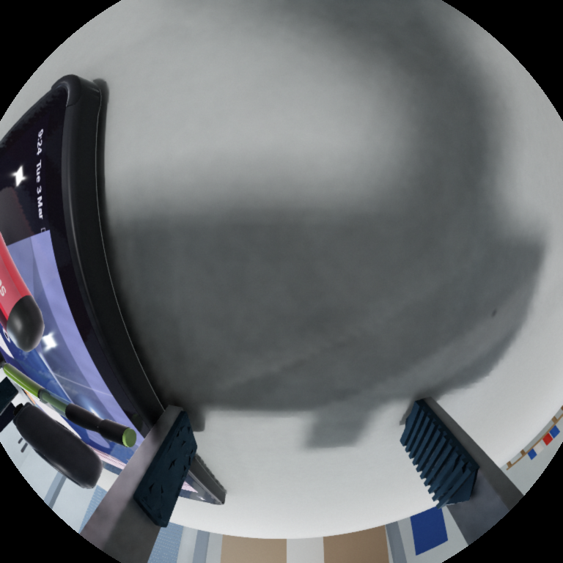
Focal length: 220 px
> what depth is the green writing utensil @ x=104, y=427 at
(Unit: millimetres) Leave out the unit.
57
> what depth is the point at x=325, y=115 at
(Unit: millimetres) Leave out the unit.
38
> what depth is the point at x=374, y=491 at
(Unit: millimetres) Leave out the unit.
131
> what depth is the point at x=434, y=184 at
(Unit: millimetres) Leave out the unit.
43
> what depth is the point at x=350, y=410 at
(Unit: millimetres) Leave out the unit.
72
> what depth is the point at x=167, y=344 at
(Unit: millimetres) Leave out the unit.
60
